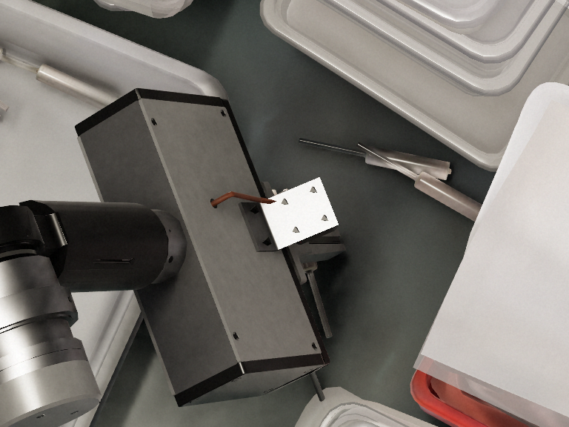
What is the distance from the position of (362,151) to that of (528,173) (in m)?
0.180

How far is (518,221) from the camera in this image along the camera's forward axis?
36.53 inches

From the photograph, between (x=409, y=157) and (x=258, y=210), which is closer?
(x=258, y=210)

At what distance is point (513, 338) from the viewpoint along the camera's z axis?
931 mm

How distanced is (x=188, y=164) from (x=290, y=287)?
0.086 m

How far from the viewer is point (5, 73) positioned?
110.6 cm

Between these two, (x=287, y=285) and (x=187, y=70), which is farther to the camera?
(x=187, y=70)

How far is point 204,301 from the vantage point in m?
0.910

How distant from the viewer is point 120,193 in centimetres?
93.7

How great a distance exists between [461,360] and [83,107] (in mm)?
296

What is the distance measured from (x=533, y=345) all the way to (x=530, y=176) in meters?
0.084

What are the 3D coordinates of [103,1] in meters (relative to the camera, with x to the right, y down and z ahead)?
(-0.101, -0.119, 1.054)

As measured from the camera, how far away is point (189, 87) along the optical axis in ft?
3.479

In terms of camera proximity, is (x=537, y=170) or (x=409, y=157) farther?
(x=409, y=157)

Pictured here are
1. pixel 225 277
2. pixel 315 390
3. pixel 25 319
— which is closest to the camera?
pixel 25 319

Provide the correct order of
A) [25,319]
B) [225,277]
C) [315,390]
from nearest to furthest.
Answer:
[25,319] < [225,277] < [315,390]

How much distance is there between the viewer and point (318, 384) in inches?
41.61

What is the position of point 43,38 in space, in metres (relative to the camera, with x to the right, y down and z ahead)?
(-0.138, -0.100, 1.081)

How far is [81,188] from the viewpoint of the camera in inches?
42.87

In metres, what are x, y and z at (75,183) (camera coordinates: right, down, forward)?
(-0.121, -0.017, 1.090)

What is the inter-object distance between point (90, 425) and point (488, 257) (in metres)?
0.239

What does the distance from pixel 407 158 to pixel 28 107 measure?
0.223 m

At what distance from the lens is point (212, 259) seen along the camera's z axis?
0.919 meters
